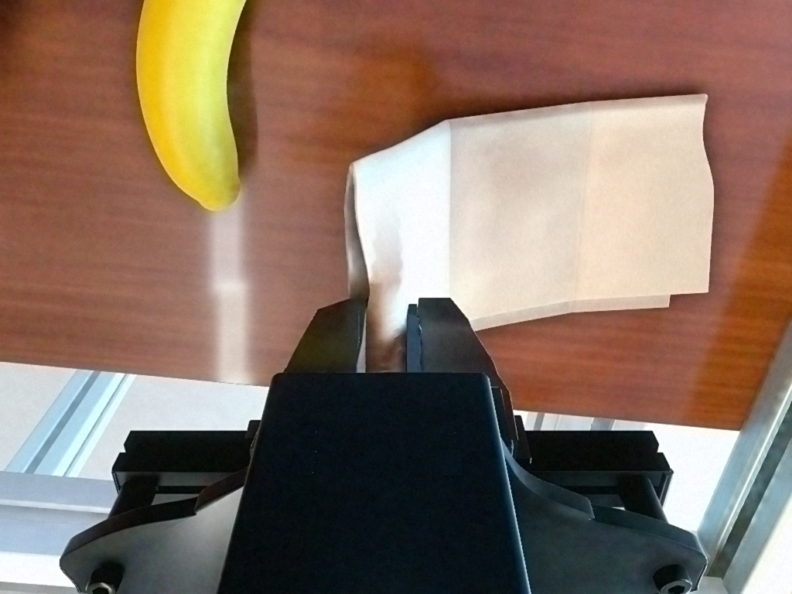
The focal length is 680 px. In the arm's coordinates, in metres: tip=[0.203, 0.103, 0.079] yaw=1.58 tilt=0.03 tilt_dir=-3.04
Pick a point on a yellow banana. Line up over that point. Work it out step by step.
Yellow banana: pixel (182, 48)
Spot straight below the gripper: (389, 246)
Gap right in the image ≈ -0.047 m
Gap up in the image ≈ 0.063 m
Image right, in the arm's axes = (cos(yaw), sin(yaw)) = (cos(1.58), sin(1.58)) = (-0.009, 1.000)
Image up, in the arm's axes = (-sin(yaw), cos(yaw)) = (-1.000, -0.009)
Move = gap right * image right + gap up * image up = -0.047 * (-0.009, 1.000) + 0.063 * (-1.000, -0.009) = (-0.063, -0.048) m
New position = tip + move = (0.203, 0.103) + (-0.063, -0.048) = (0.140, 0.055) m
Distance to move = sqrt((-0.063)^2 + (-0.048)^2) = 0.079 m
Lined up before the move (within 0.02 m)? 0.079 >= 0.02, so no
